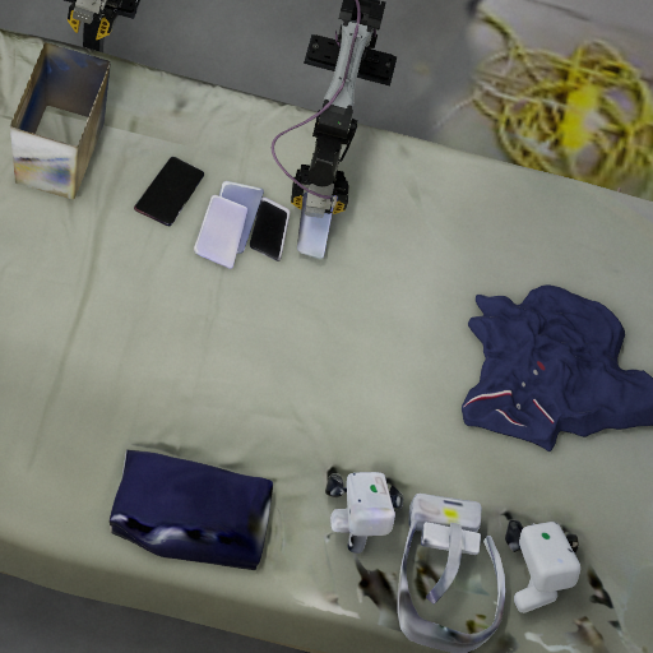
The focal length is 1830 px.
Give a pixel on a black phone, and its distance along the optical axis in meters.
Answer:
[268,216], 4.095 meters

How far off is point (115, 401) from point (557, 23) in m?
1.90

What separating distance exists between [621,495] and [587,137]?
1309 mm

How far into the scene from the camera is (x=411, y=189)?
4.19 m

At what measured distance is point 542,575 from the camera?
3634 millimetres

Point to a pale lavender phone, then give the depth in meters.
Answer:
(223,245), 4.034 meters

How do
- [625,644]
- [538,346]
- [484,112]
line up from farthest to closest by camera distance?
[484,112] > [538,346] > [625,644]

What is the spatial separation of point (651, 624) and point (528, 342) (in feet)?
2.17

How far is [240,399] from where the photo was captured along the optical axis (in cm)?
388.8

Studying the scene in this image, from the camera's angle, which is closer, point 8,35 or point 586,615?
point 586,615

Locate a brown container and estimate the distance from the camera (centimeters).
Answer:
(40, 170), 397.5 centimeters

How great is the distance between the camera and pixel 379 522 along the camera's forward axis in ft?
11.97

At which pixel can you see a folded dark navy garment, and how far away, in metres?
[230,504], 3.697 metres

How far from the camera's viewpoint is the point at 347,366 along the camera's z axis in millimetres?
3957

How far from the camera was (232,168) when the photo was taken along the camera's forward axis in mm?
4154

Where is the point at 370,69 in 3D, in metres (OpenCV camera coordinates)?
(0.103, -0.604, 4.308)

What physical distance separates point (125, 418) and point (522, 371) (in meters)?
0.86

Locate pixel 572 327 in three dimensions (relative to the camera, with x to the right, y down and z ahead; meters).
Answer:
(0.542, 0.001, 4.048)

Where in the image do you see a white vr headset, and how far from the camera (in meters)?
[458,527], 3.725 meters

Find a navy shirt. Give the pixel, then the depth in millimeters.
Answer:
[529,397], 3962 millimeters

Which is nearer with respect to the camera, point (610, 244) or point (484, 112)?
point (610, 244)

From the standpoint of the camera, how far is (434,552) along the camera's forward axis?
3783mm

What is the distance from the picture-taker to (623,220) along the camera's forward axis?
4230 mm
